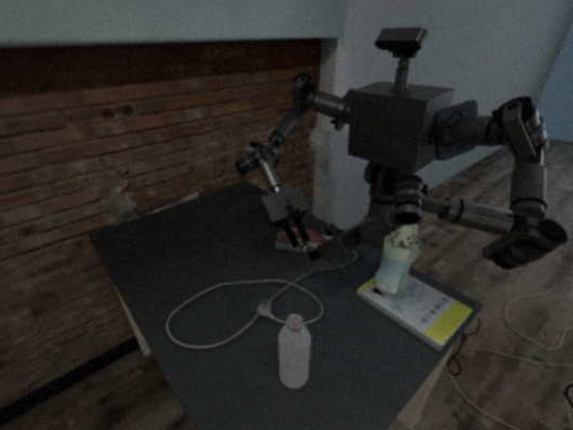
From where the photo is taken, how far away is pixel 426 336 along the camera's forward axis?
0.764m

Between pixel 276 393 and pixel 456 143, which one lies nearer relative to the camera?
pixel 276 393

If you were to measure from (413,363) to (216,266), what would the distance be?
66.3cm

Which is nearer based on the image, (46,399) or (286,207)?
(286,207)

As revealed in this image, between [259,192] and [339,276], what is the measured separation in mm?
715

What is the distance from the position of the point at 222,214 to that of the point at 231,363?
0.754 metres

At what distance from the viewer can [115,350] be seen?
4.842ft

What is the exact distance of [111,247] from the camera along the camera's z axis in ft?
3.709

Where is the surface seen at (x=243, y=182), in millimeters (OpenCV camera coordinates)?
(-240, -174, 1651)

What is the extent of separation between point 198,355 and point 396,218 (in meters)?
0.581

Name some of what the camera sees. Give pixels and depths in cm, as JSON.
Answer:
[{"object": "translucent bottle", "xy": [293, 374], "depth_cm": 63.1}, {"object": "power cord", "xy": [265, 308], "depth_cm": 83.5}, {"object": "light blue tumbler", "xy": [397, 272], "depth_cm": 84.7}]

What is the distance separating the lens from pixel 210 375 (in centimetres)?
68.4

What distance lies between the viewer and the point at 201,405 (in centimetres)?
62.5

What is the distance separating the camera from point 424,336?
769 mm

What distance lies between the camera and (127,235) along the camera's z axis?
120.3 cm

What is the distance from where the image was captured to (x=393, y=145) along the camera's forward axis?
3.553ft

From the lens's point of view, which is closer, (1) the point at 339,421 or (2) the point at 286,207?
(1) the point at 339,421

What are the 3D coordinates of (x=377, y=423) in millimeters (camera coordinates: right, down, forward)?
(187, 435, 600)
